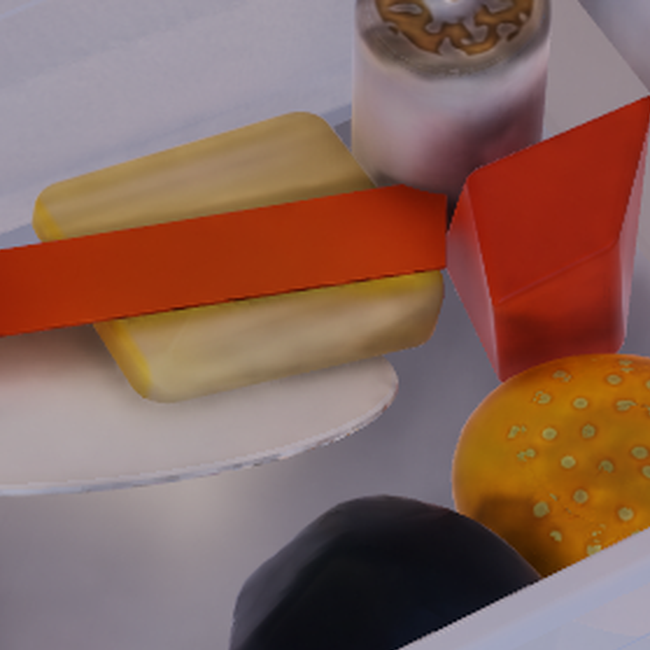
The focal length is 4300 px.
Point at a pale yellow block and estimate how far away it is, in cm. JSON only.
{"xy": [241, 338], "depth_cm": 80.6}
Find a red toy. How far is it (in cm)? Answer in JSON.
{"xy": [560, 297], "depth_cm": 80.9}
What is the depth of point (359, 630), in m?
0.739
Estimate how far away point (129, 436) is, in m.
0.792
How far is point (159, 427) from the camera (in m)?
0.796
